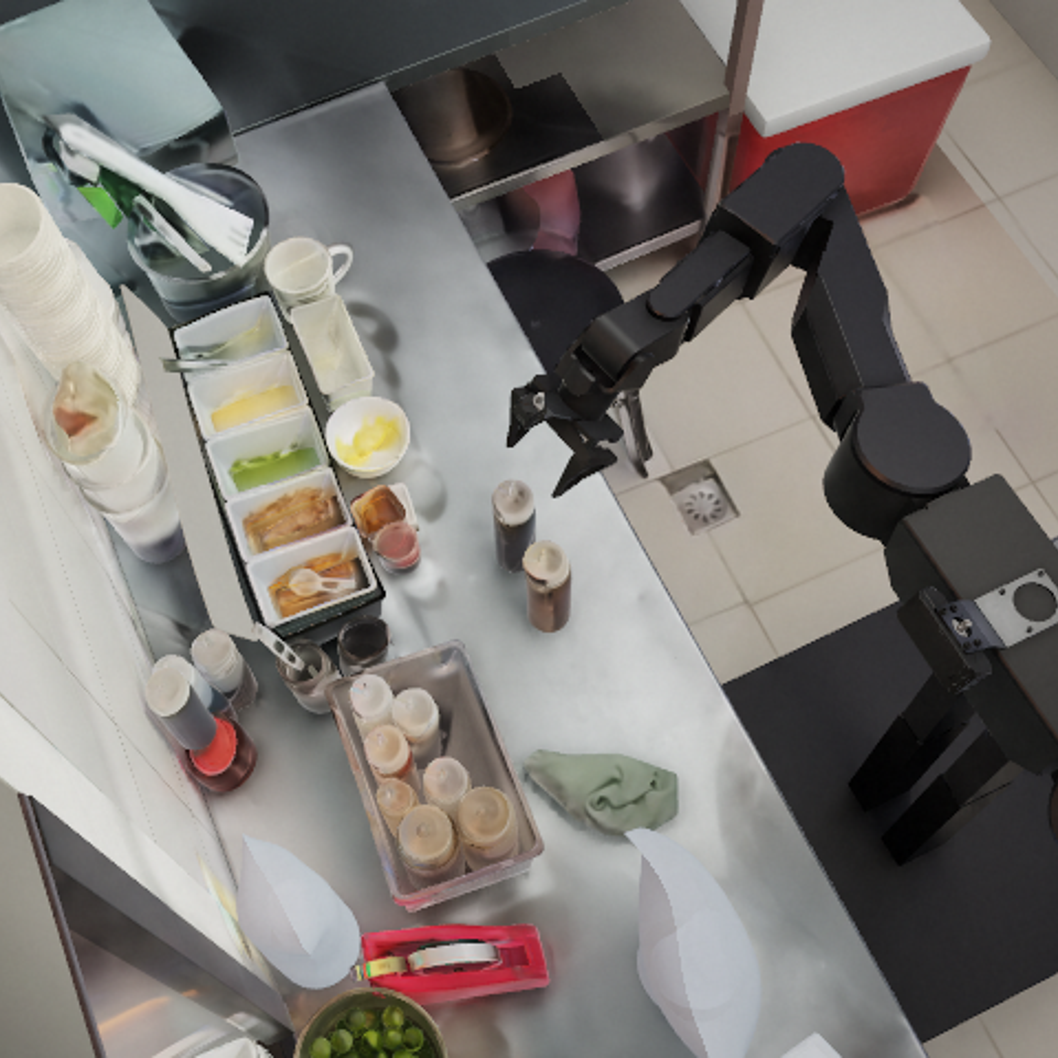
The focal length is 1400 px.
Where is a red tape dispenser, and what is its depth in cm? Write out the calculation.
Pixel: (452, 968)
Edge pixels: (450, 923), (458, 998)
Apparent size = √((458 - 450)² + (998 - 923)²) = 75 px
Real size ≈ 8.1 cm
Distance = focal length × real size / apparent size = 1400 × 8.1 / 75 = 151.2 cm
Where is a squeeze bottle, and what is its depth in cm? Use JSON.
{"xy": [397, 765], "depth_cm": 149.1}
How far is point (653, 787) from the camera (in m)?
1.584
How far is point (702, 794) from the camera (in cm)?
160.6
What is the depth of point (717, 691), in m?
1.658
